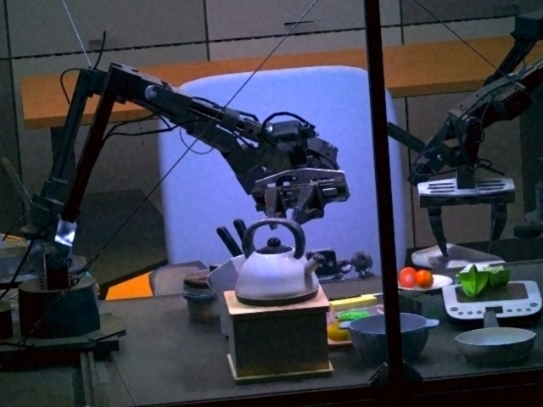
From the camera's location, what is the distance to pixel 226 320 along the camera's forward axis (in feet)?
13.217

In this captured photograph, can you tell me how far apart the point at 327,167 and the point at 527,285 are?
401mm

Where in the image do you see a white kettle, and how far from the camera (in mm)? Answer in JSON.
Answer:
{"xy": [254, 285], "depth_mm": 3772}

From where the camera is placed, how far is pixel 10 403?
12.348 feet

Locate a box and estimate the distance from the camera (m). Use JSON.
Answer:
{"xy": [298, 352], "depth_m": 3.772}

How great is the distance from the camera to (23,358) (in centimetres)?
393.8

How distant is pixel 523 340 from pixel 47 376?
28.78 inches

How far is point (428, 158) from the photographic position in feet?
15.432

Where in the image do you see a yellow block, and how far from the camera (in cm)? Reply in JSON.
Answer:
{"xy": [333, 307], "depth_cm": 406.4}

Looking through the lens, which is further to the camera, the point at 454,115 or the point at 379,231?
the point at 454,115

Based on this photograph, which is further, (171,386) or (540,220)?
(540,220)

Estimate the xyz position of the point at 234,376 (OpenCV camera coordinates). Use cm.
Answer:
(-5.5, 25.7, 378.0)

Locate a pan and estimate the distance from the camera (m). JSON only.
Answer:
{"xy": [492, 337], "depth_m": 3.870}

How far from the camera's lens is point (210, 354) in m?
3.958

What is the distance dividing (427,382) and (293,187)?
0.430m

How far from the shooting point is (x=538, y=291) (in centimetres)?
406.5

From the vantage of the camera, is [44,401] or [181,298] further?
[181,298]

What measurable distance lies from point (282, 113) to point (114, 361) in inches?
18.48

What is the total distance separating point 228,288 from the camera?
401.1 centimetres

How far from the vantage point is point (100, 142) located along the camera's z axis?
3963mm

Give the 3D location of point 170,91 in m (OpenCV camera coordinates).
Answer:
(-0.157, -0.174, 3.931)
